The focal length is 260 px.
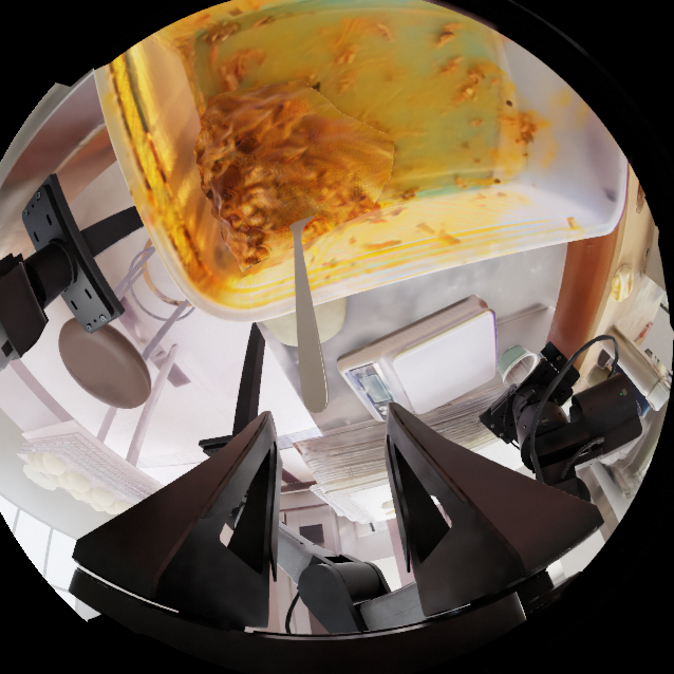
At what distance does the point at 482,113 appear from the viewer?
169 millimetres

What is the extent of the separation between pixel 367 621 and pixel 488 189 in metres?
0.462

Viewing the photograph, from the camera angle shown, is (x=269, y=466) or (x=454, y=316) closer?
(x=269, y=466)

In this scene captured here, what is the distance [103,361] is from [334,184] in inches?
24.32

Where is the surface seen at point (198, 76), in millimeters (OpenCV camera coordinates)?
(-123, -230, 124)

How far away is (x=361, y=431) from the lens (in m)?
0.477

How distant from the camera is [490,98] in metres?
0.157

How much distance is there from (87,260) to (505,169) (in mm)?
492

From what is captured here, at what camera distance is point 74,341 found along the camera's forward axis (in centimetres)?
38.1

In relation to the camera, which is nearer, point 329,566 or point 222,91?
point 222,91

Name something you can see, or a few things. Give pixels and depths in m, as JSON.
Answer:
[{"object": "white digital scale", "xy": [447, 347], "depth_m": 0.312}, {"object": "grey metal utensil", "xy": [311, 388], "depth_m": 0.130}, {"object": "orange meat filling", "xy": [244, 172], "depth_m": 0.129}, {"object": "brown round disc", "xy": [96, 362], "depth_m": 0.425}, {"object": "steel flask", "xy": [628, 354], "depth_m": 0.298}]

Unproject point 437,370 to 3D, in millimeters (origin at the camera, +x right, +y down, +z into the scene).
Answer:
(137, 45, 336)

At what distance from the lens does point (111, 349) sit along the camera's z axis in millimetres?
414

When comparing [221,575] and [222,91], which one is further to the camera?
[222,91]

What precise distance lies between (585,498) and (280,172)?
32.0 cm

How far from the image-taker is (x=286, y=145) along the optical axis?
137mm

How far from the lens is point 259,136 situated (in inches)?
5.10

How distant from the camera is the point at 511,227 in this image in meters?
0.144
